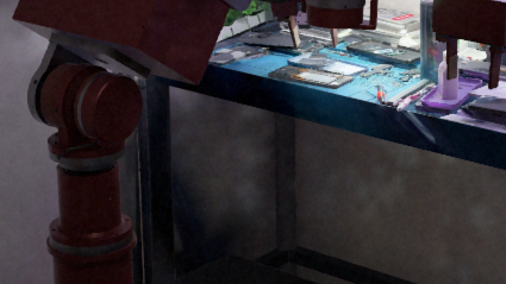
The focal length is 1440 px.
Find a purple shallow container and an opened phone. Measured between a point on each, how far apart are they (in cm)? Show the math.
Purple shallow container: at (467, 82), depth ≈ 275.7 cm
Opened phone: at (323, 76), depth ≈ 282.2 cm
Difference in the image plane ≈ 27.5 cm
Depth difference = 282.2 − 275.7 = 6.5 cm
Total distance = √(difference in the image plane² + depth difference²) = √(27.5² + 6.5²) = 28.3 cm
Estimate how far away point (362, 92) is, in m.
2.755
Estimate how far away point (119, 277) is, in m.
2.329
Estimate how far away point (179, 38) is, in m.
2.228
